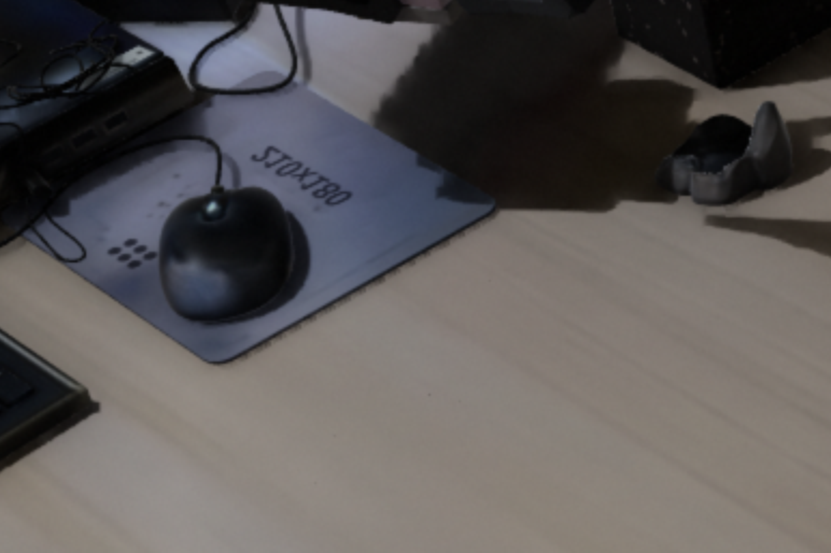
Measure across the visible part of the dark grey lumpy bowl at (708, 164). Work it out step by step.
Physical size ~ 7.2 cm
Endpoints: (657, 182), (789, 136)
Size in pixels = sqrt((789 - 657)**2 + (182 - 136)**2) = 140 px
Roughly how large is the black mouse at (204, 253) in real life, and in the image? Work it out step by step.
Physical size ~ 6.8 cm
Endpoints: (157, 253), (292, 253)
Size in pixels = 292 - 157 = 135 px
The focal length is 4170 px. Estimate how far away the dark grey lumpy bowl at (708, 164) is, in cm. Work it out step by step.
Distance from the camera = focal length * physical size / size in pixels = 4170 * 7.2 / 140 = 214.5 cm
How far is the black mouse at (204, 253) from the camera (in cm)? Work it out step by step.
Distance from the camera = focal length * physical size / size in pixels = 4170 * 6.8 / 135 = 210.0 cm
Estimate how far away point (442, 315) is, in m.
2.04
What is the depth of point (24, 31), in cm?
227.7
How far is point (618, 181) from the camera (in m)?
2.11
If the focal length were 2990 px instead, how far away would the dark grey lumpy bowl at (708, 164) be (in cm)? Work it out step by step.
Distance from the camera = focal length * physical size / size in pixels = 2990 * 7.2 / 140 = 153.8 cm
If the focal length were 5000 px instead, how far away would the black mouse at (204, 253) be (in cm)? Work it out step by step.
Distance from the camera = focal length * physical size / size in pixels = 5000 * 6.8 / 135 = 251.9 cm
